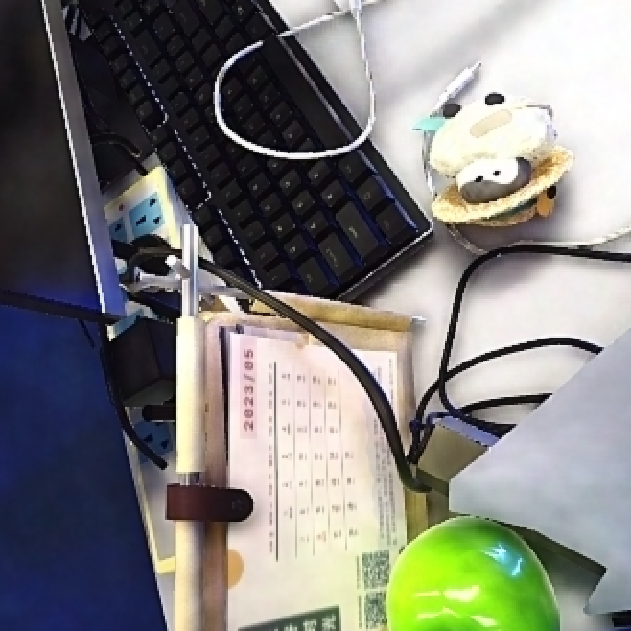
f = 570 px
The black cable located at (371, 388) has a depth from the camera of 10.1 inches.
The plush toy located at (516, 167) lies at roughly 11.9 inches from the camera.
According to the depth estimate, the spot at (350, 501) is 11.6 inches from the camera.
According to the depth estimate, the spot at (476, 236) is 14.1 inches from the camera.
